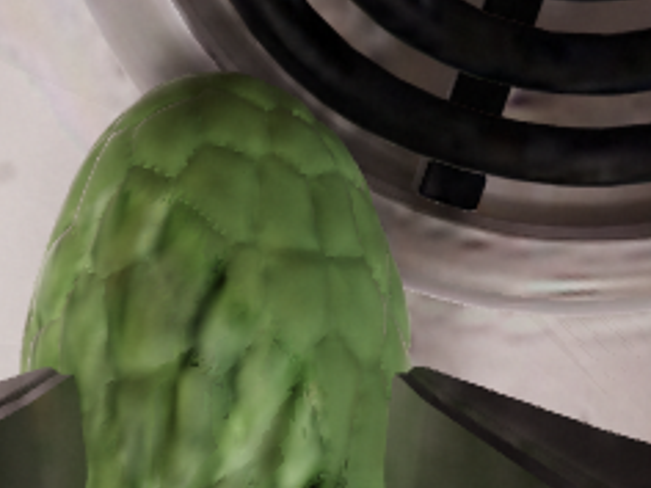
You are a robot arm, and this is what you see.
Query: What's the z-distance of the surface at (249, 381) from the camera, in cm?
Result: That's 12.1 cm.
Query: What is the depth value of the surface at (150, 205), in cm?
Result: Looks like 12.7 cm.
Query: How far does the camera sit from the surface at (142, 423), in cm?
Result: 12.0 cm, roughly.
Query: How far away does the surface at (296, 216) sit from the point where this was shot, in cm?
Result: Its depth is about 12.9 cm.
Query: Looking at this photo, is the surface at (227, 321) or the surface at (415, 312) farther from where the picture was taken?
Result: Farther: the surface at (415, 312)
